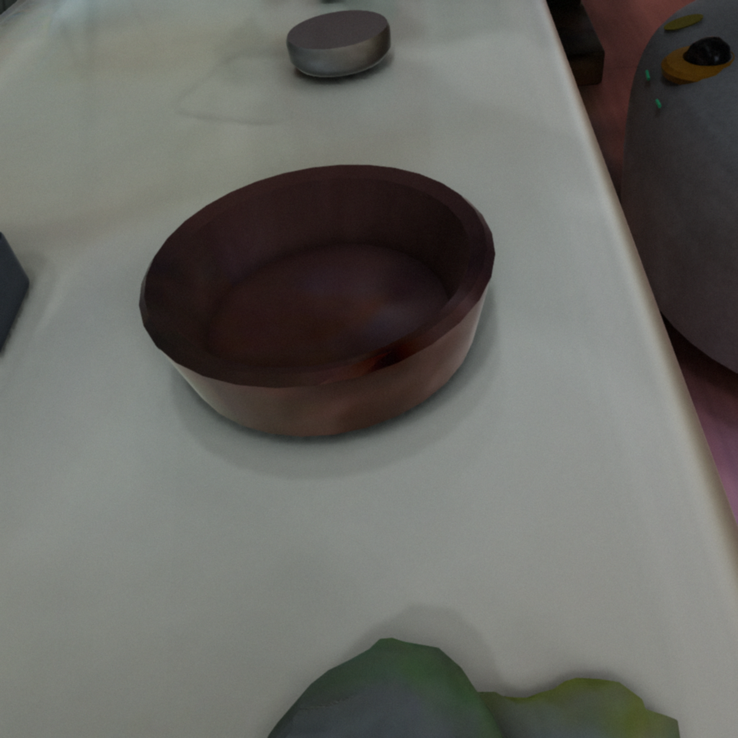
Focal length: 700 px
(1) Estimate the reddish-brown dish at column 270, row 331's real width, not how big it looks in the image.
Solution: 8.1 centimeters
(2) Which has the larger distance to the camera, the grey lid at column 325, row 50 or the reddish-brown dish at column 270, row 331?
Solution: the grey lid
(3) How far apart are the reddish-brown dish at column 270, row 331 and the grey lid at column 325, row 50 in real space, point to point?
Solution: 17.2 centimeters
